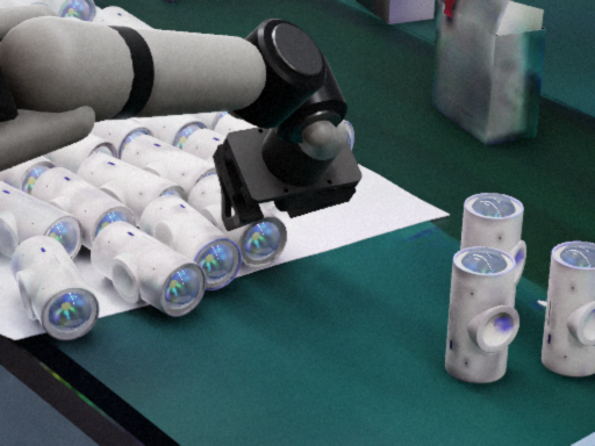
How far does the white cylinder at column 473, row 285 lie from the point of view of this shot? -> 5.0 ft.
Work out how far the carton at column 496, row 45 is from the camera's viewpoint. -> 6.4 ft.
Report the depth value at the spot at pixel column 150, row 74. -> 4.5 ft.
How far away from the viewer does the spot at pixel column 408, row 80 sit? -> 7.0 ft.
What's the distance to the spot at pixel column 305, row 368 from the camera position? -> 5.2 ft.
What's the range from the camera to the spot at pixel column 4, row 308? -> 5.4 ft.
